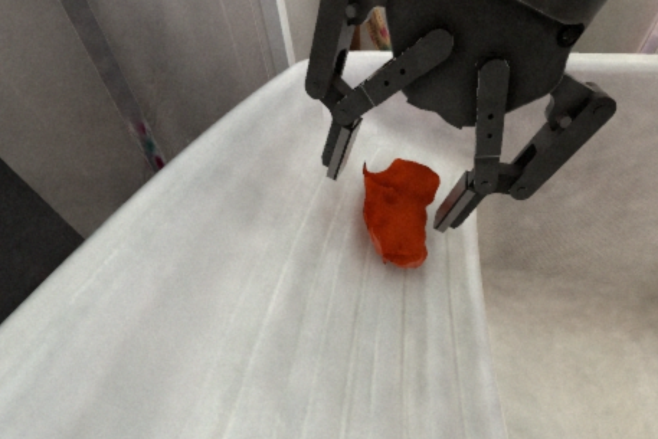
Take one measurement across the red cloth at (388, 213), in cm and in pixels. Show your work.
Real size ≈ 4.5 cm
Edges: (362, 213), (427, 213)
Size in the image = 427 − 362 = 65 px
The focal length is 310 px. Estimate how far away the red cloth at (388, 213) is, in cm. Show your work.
Depth = focal length × real size ÷ size in the image = 310 × 4.5 ÷ 65 = 21.5 cm
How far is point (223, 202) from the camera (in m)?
0.162
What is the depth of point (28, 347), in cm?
8.7
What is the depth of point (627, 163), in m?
0.290
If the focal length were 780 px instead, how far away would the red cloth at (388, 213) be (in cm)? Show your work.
Depth = focal length × real size ÷ size in the image = 780 × 4.5 ÷ 65 = 54.0 cm
